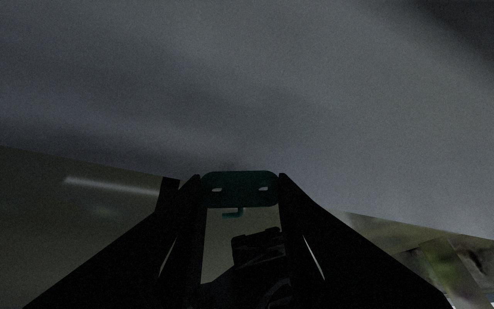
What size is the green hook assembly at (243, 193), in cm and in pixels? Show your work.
True span: about 4.4 cm
Opposite edges: (199, 195), (280, 193)
Span in pixels = sqrt((280 - 199)^2 + (195 - 193)^2) = 81 px
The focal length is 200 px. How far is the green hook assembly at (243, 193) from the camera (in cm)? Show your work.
Distance from the camera = focal length * true span / span in pixels = 200 * 4.4 / 81 = 10.9 cm
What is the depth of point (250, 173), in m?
0.116
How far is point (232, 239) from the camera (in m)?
0.243
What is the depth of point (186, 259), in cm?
8.9
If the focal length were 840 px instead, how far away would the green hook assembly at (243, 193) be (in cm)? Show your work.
Distance from the camera = focal length * true span / span in pixels = 840 * 4.4 / 81 = 45.6 cm
